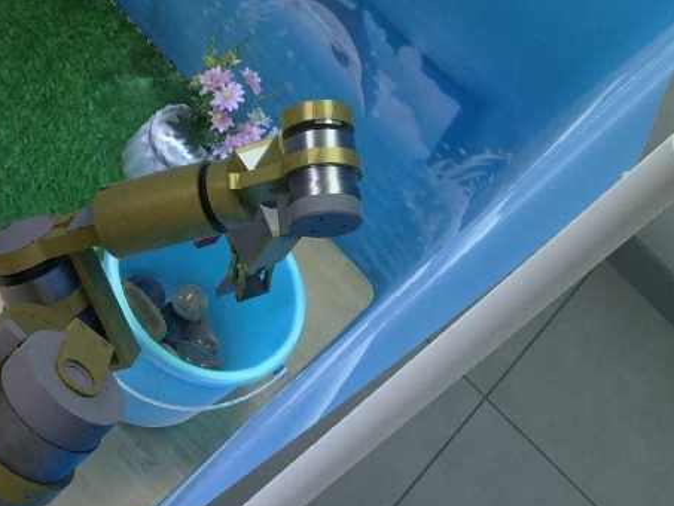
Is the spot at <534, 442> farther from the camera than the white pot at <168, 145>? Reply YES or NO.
YES
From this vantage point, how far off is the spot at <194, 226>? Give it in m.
2.01 metres
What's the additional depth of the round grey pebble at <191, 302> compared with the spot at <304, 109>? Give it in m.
0.50 metres
